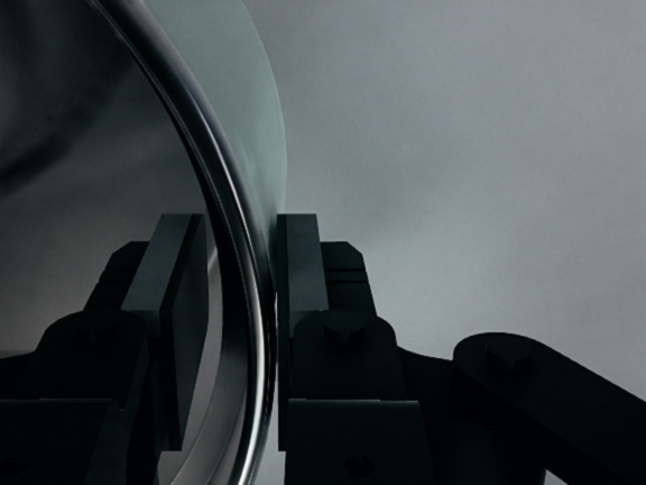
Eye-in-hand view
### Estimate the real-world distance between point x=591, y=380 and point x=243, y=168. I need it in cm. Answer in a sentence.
The segment joining point x=591, y=380 and point x=243, y=168 has a length of 5.4 cm.

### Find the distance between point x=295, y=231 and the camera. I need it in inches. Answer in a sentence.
Looking through the camera, point x=295, y=231 is about 4.9 in away.

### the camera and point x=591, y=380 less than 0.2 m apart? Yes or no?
Yes

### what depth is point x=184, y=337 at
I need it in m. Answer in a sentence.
From the viewpoint of this photo, point x=184, y=337 is 0.112 m away.

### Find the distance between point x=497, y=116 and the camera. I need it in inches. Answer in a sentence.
In this image, the depth of point x=497, y=116 is roughly 10.4 in.

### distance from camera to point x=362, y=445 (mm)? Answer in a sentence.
The distance from the camera to point x=362, y=445 is 67 mm.

